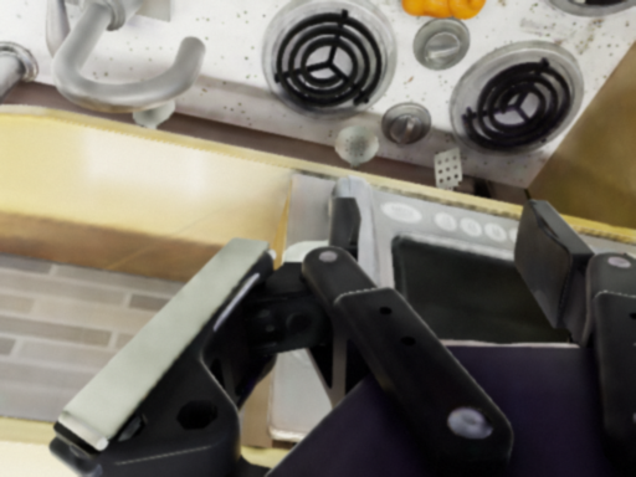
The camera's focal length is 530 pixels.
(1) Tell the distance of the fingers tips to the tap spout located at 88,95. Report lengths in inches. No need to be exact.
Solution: 11 inches
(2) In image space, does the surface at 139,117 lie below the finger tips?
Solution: no
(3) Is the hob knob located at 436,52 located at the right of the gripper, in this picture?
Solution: yes
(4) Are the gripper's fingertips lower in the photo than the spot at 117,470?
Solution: no
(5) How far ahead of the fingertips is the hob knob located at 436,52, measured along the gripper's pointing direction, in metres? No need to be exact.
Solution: 0.37 metres
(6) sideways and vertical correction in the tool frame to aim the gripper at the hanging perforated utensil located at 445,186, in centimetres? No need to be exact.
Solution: right: 7 centimetres; down: 12 centimetres
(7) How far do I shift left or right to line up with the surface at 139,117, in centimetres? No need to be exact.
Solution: left: 21 centimetres
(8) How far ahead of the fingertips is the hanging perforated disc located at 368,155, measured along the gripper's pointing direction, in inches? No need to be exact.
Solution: 13 inches
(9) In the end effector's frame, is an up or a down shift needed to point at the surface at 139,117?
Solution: down
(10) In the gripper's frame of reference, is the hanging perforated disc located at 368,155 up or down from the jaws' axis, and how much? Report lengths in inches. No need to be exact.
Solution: down: 4 inches
